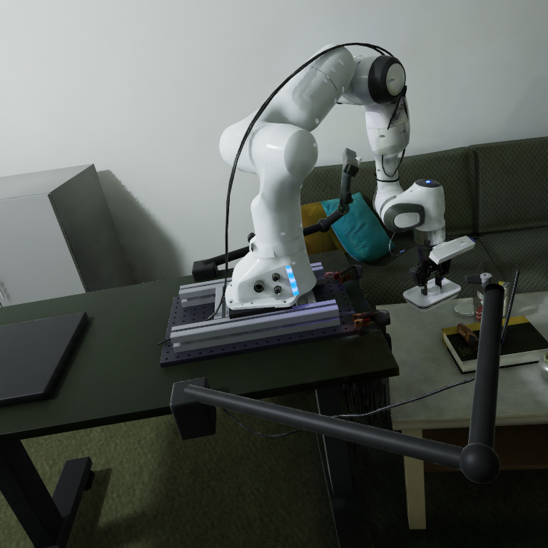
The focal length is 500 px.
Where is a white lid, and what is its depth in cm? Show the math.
Pixel: (434, 290)
Endpoints: (409, 304), (455, 283)
Span in the image = sqrt((455 - 409)**2 + (304 - 283)**2) = 51 px
Physical span ~ 16.4 cm
Distance from the camera = focal length * physical span / span in the image = 500 * 16.4 / 51 = 160.8 cm
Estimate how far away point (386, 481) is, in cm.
162.3
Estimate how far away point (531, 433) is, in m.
1.471
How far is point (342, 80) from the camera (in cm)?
107.8
